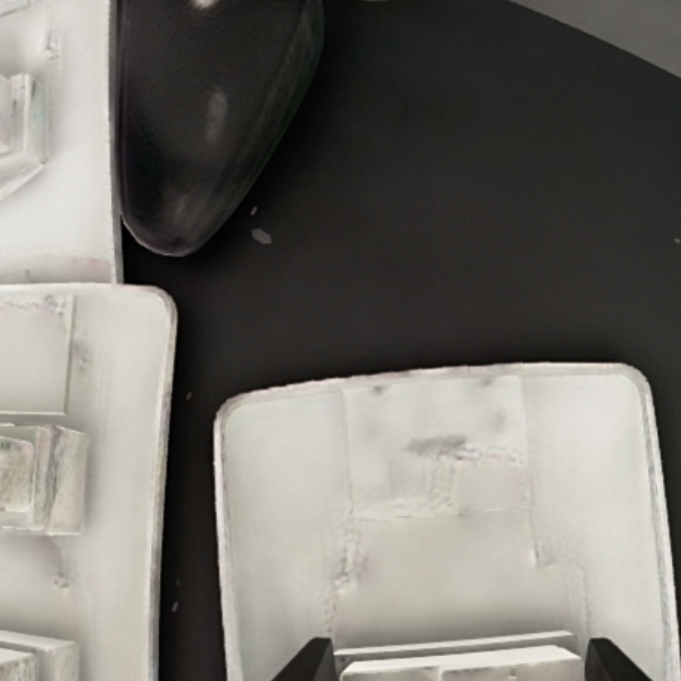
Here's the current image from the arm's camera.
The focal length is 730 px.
distance from camera to the white switch plate located at 40,548? Tell me briefly. -> 13.7 cm or so.
Compute the norm of the vector from the point at 471,505 to the white switch plate located at 40,548. Tell me briefly. -> Looks like 8.7 cm.
depth check: the point at 201,350 vs the point at 475,488, which is farther
Answer in a sentence. -> It's the point at 201,350.
Along the viewing direction, how far away is the point at 106,488? Tell me briefly. -> Somewhere near 13.7 cm.
